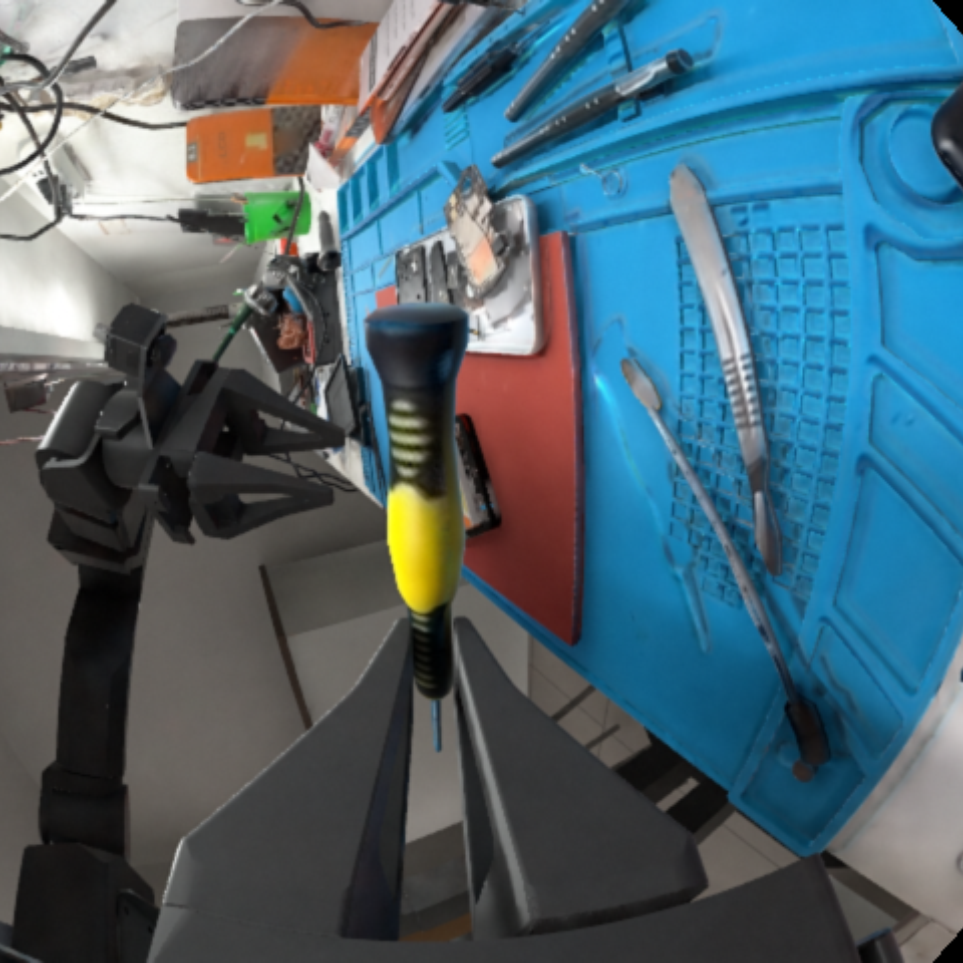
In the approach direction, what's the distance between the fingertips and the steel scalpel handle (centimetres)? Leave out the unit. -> 4.6
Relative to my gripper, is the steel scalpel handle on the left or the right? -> right
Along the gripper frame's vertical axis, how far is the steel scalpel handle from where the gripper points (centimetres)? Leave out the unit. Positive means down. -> -6.2
